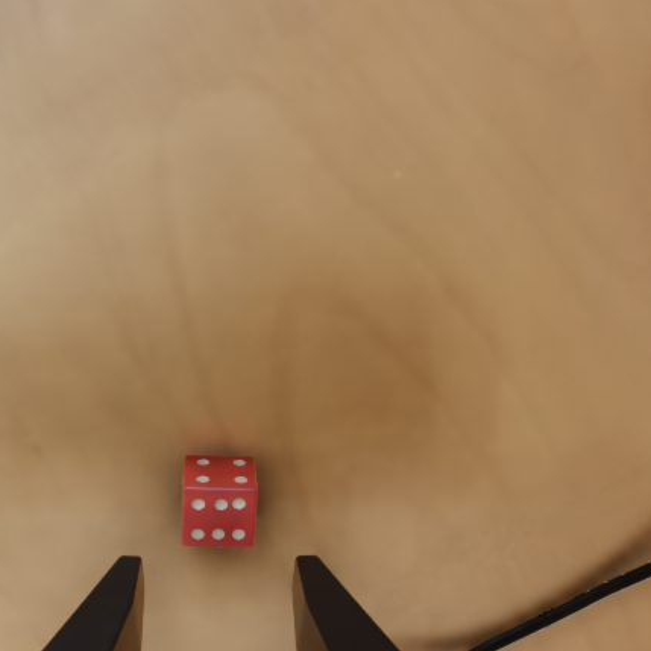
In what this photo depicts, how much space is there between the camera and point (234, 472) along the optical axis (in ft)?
0.474

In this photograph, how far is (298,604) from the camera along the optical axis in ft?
0.411

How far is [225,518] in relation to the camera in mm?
140

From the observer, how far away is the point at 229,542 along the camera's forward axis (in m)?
0.142
